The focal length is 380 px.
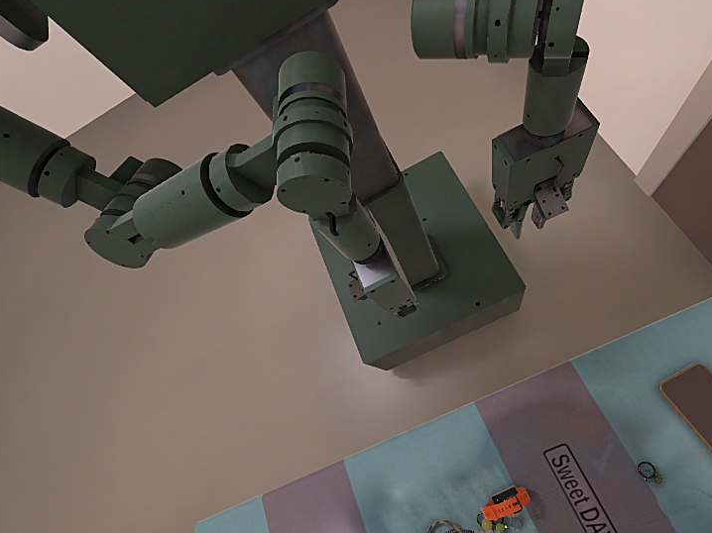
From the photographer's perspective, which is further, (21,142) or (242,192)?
(21,142)

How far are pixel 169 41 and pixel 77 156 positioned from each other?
0.183 metres

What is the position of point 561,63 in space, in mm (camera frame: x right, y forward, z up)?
(156, 288, 154)

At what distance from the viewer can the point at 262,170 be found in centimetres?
32.7

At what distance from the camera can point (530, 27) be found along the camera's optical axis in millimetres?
260

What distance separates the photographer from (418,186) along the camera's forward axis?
1.327 metres

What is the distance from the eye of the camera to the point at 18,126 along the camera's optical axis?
0.421m

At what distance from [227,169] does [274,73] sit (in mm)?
197

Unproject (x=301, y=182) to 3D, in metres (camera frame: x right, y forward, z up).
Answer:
(-0.037, 0.269, 0.058)

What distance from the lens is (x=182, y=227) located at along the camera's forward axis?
0.366m

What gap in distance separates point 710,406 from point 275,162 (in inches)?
27.48

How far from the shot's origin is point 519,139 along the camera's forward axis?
15.27 inches

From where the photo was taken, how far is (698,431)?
544 millimetres

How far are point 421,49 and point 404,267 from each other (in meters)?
0.781

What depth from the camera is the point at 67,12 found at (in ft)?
1.055

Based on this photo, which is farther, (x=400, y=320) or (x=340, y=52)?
(x=400, y=320)

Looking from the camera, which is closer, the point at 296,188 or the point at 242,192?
the point at 296,188

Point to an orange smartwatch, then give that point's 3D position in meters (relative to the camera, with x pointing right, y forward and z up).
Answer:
(516,497), at (0.235, 0.550, -0.340)
